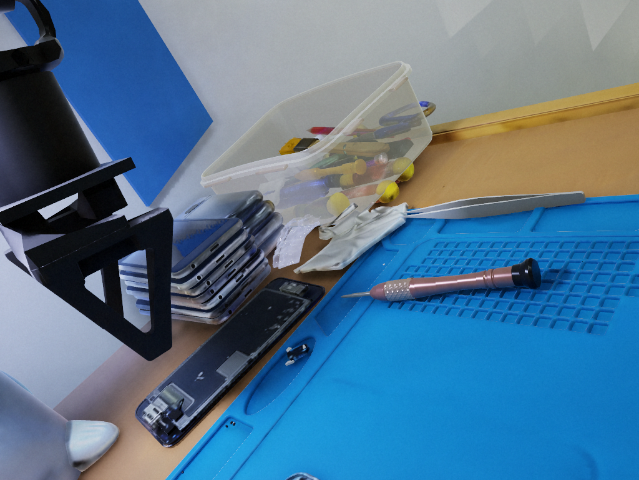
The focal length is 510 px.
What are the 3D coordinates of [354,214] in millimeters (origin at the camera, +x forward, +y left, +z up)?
(382, -26, 19)

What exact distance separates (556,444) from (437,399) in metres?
0.052

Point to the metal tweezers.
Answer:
(492, 209)

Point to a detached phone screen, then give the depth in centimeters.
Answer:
[279,306], 34.7 centimeters

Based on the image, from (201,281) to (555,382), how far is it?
0.784 ft

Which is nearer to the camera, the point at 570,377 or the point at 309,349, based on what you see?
the point at 570,377

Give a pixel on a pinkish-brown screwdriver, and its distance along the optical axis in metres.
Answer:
(518,278), 0.239 metres

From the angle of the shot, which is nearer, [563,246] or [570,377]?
[570,377]

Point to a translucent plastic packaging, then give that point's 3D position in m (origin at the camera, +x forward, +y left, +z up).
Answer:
[294, 242], at (0.405, 0.020, -0.002)

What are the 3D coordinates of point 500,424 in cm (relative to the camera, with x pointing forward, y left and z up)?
(19.2, -6.8, -7.0)

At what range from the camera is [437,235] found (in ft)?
1.064

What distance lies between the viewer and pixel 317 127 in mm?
533

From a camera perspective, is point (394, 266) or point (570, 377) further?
point (394, 266)

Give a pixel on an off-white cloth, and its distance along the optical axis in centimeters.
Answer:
(372,227), 35.9 centimeters

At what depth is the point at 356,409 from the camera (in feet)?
0.769

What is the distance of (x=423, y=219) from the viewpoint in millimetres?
355

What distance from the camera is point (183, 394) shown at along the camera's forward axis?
1.032 ft

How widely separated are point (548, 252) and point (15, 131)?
0.272 m

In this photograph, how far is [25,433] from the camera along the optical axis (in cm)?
28.3

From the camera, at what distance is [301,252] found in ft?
1.351

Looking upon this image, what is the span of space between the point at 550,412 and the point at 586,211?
0.133 m

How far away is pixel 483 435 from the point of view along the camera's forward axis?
7.54 inches
